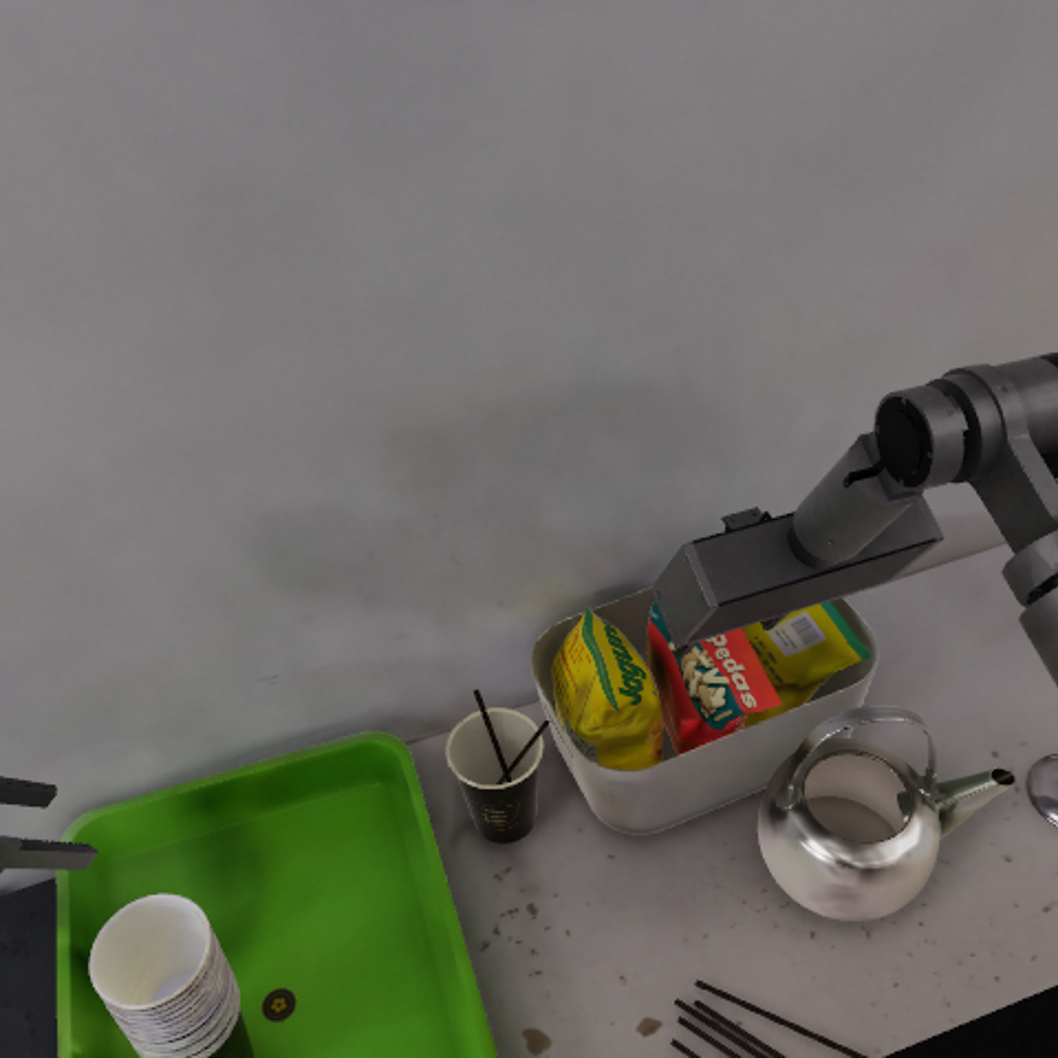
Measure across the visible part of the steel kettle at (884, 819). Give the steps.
Real size ≈ 12.7 cm
Edges: (800, 747), (934, 863)
Size in pixels = √((934 - 800)² + (863 - 747)²) = 177 px
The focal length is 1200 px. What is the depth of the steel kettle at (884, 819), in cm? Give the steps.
Depth = focal length · real size / size in pixels = 1200 · 12.7 / 177 = 86.1 cm
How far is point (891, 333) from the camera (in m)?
0.901
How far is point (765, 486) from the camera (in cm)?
96.6
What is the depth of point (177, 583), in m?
0.835
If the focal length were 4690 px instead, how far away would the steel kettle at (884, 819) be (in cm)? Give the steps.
Depth = focal length · real size / size in pixels = 4690 · 12.7 / 177 = 336.5 cm
